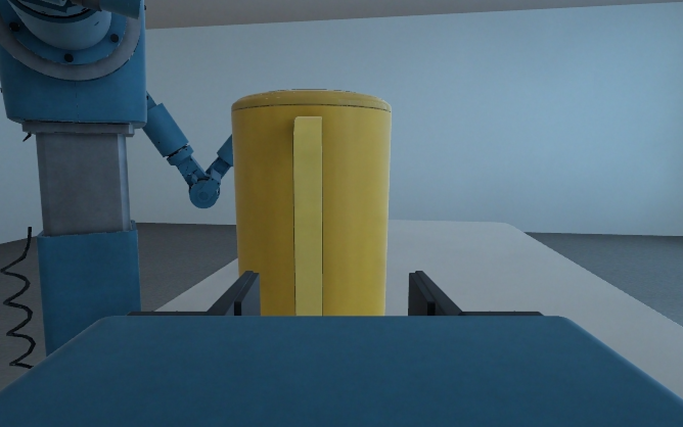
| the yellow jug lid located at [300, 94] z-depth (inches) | 12.5 |
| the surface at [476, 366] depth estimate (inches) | 3.6 |
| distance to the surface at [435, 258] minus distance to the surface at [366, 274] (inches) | 21.0 |
